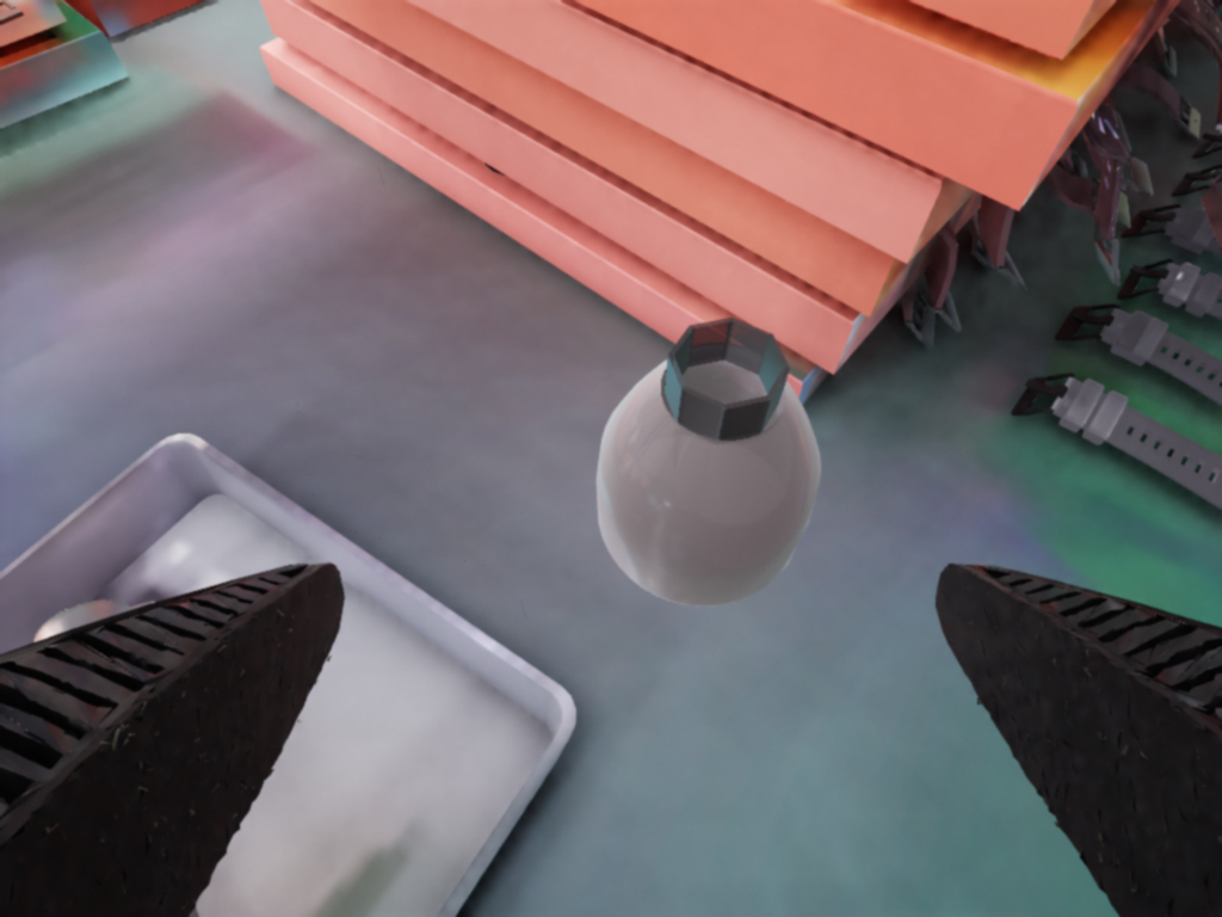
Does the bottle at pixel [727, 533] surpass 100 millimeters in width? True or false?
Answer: false
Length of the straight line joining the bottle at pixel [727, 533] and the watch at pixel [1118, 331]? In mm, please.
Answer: 199
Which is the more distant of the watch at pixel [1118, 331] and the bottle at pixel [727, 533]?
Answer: watch
